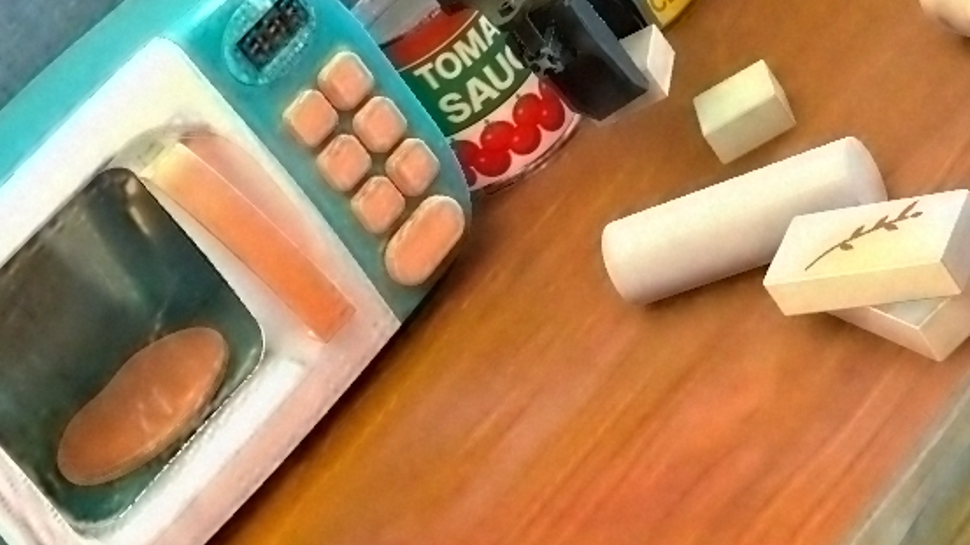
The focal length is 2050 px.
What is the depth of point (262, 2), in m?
0.75
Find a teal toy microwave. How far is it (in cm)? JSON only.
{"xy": [181, 297], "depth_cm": 74.2}
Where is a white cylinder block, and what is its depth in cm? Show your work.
Location: (718, 228)
Opposite edges: (608, 272), (880, 173)
Apparent size = √((880 - 608)² + (272 - 173)²) = 289 px
True size ≈ 9.4 cm
Depth = focal length × true size / apparent size = 2050 × 9.4 / 289 = 66.7 cm
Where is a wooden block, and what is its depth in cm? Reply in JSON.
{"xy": [927, 256], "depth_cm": 57.7}
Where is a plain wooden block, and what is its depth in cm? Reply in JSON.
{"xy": [732, 125], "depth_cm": 73.5}
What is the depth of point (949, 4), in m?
0.69
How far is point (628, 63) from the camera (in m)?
0.72
